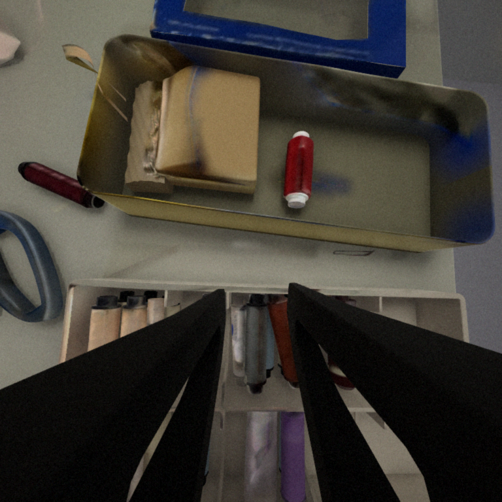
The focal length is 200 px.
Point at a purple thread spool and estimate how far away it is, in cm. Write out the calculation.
Position in the image: (289, 472)
Opposite edges: (281, 456), (304, 456)
Apparent span = 304 - 281 = 23 px
Real span: about 1.4 cm
Depth = focal length * real span / apparent span = 200 * 1.4 / 23 = 12.2 cm
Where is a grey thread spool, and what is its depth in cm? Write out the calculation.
Position in the image: (259, 359)
Opposite edges: (255, 394), (256, 294)
Apparent span = sqrt((256 - 255)^2 + (394 - 294)^2) = 100 px
Real span: about 6.1 cm
Depth = focal length * real span / apparent span = 200 * 6.1 / 100 = 12.2 cm
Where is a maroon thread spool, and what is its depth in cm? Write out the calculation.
Position in the image: (51, 176)
Opposite edges: (57, 194), (65, 175)
Apparent span = sqrt((65 - 57)^2 + (194 - 175)^2) = 21 px
Real span: about 1.5 cm
Depth = focal length * real span / apparent span = 200 * 1.5 / 21 = 14.3 cm
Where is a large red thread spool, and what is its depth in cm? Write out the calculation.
Position in the image: (303, 146)
Opposite edges: (296, 208), (301, 131)
Apparent span = sqrt((301 - 296)^2 + (208 - 131)^2) = 77 px
Real span: about 6.0 cm
Depth = focal length * real span / apparent span = 200 * 6.0 / 77 = 15.6 cm
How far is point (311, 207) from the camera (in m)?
0.166
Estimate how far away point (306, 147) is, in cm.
15.0
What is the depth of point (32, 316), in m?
0.133
